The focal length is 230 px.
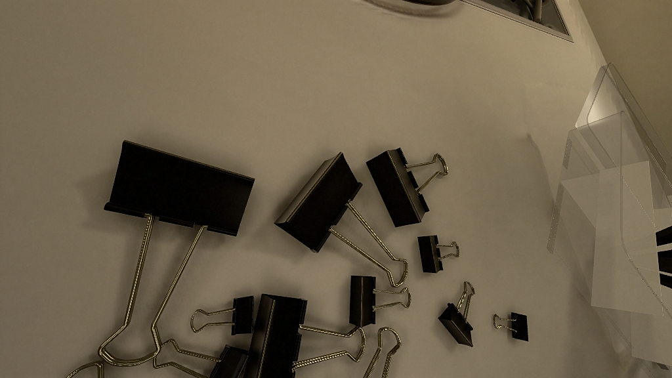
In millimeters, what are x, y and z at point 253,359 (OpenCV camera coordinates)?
(-36, 76, 104)

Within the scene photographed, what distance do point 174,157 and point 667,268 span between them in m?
0.447

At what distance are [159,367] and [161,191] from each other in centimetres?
7.0

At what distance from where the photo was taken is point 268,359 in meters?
0.099

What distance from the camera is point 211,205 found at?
10.5cm

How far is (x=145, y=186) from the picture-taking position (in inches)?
3.76

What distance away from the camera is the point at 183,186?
100 mm

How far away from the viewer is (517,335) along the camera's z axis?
0.190 m

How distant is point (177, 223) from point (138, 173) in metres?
0.025

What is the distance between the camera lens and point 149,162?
0.094 m

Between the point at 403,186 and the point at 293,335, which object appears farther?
the point at 403,186

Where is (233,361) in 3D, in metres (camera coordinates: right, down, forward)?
(-0.045, 0.075, 0.102)

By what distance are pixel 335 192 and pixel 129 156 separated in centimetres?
9.2

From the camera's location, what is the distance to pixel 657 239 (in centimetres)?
26.6

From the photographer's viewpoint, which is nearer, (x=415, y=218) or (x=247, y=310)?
(x=247, y=310)

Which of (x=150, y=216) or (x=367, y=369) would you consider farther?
(x=367, y=369)

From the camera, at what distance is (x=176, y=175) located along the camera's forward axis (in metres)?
0.098
